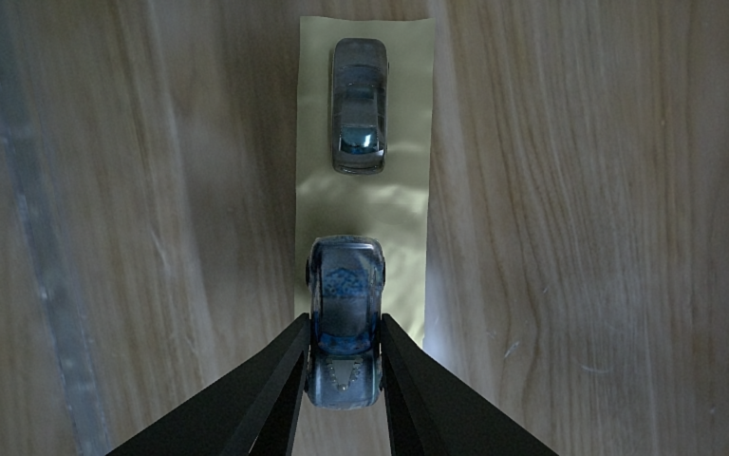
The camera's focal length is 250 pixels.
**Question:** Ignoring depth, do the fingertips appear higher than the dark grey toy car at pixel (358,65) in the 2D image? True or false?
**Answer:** False.

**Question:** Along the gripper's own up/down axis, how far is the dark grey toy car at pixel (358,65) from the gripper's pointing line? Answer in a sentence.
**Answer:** According to the wrist camera, the dark grey toy car at pixel (358,65) sits relative to the claw's center line at 110 mm up.

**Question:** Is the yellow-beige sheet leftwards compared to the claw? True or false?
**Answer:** False.

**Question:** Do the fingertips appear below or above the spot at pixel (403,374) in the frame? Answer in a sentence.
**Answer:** The fingertips appear above the spot at pixel (403,374) in the frame.

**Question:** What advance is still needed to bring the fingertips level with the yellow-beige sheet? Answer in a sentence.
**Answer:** The along-axis distance from the fingertips to the yellow-beige sheet works out to 61 mm.

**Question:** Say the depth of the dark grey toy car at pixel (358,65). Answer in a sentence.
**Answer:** The dark grey toy car at pixel (358,65) is at a depth of 132 mm.

